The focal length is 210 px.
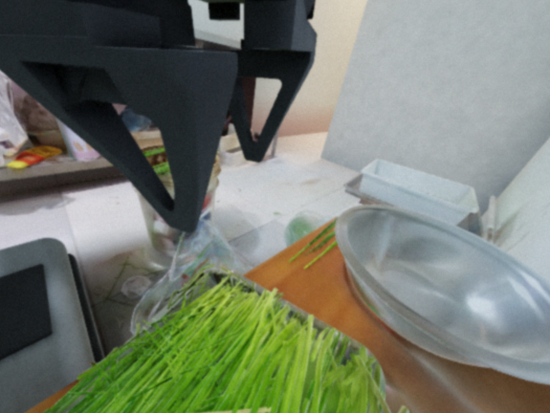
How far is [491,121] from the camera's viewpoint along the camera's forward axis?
140.5 centimetres

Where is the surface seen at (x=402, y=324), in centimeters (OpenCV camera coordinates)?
(17.2, 16.2, 30.4)

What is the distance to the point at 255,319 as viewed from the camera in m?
0.245

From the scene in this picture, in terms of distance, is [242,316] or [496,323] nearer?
[242,316]

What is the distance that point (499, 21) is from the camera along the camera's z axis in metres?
1.279

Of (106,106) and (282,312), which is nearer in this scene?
(106,106)

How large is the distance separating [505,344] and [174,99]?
536 millimetres

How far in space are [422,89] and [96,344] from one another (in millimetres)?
2127

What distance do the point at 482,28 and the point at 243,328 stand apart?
6.561 ft

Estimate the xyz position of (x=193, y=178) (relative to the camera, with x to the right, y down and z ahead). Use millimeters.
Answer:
(-27, -9, 65)

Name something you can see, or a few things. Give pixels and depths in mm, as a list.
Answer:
- steel bowl (429, 272): 494 mm
- rectangular tray (216, 280): 333 mm

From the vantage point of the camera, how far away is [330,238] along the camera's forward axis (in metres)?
0.530

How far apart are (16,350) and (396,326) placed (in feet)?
1.976

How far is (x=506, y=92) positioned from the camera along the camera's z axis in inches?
52.65

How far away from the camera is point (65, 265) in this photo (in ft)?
1.514

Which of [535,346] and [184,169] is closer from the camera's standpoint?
[184,169]

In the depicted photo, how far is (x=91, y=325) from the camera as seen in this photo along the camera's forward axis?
436 mm

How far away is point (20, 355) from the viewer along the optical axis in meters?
0.297
